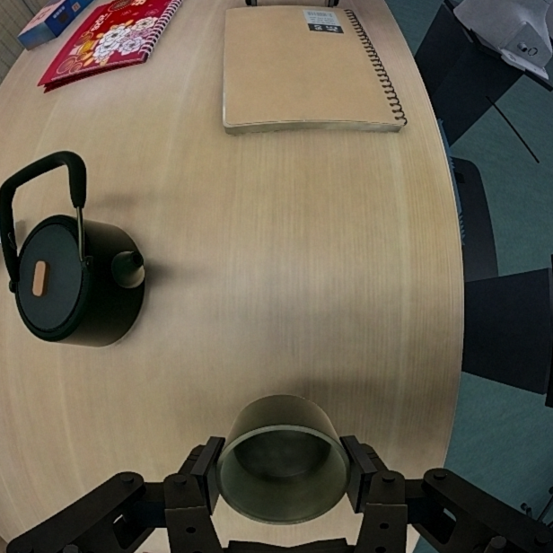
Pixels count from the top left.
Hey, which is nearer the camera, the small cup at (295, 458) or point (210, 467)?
point (210, 467)
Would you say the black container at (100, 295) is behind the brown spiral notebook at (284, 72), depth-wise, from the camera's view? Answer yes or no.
no
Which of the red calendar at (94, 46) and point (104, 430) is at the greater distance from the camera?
the red calendar at (94, 46)
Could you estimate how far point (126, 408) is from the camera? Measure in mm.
170 mm
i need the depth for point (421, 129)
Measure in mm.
199 mm
